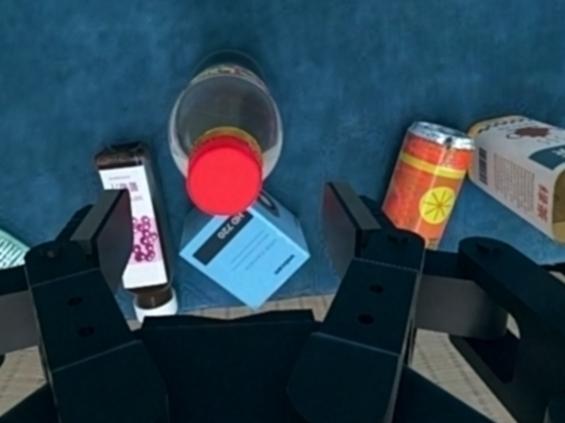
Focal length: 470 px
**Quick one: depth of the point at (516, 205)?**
38.9 cm.

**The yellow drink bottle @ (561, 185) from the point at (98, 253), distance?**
31.7 cm.

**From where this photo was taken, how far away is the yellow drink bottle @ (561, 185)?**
32.9 cm.

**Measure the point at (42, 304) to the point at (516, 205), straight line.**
38.3 cm.

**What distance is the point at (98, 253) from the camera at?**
11.4 cm.

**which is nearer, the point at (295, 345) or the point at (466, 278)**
The point at (295, 345).

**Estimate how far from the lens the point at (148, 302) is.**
43.9 cm.

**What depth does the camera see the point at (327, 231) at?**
15.3 cm.

